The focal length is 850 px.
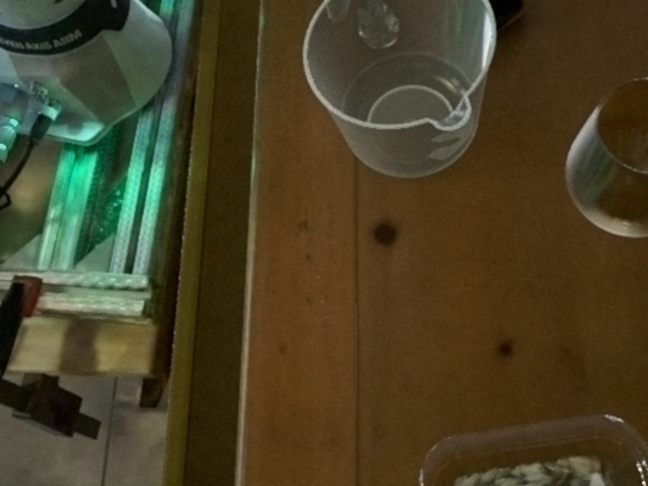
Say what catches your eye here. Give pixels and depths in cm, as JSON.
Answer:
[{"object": "clear glass container", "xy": [631, 143], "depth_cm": 61.8}, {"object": "translucent plastic measuring jug", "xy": [384, 94], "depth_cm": 66.5}]

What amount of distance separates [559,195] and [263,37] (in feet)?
0.942

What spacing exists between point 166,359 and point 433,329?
0.314 m

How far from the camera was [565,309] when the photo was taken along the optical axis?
605 mm

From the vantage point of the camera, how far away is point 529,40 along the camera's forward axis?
0.684m

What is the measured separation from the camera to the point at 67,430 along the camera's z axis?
2.843 ft

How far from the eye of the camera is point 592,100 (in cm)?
65.7

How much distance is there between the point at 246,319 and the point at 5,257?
32.9 cm

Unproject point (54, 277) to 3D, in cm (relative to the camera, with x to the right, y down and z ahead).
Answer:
(-24.6, 3.0, 78.7)

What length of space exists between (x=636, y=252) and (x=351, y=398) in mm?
229

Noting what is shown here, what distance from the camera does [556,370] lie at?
0.592 metres

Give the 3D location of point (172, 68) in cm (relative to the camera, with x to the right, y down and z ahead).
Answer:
(-15.3, -17.6, 84.6)

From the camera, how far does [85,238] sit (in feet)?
2.717

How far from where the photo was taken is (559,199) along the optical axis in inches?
24.95

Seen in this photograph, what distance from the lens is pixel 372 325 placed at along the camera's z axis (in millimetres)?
624
